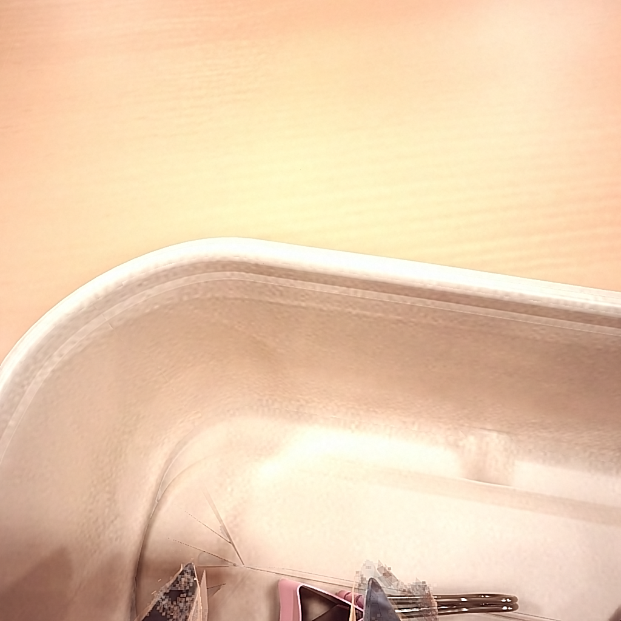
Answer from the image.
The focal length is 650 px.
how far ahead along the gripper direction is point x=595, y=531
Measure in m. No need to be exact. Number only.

0.04

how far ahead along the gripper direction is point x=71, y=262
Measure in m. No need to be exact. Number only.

0.09

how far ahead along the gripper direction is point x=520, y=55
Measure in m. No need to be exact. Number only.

0.13

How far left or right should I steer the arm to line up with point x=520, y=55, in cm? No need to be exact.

right 7

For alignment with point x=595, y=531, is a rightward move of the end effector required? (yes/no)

yes

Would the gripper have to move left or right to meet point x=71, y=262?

left

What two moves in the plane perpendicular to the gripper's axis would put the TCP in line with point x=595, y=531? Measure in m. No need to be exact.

right 0.07 / down 0.02

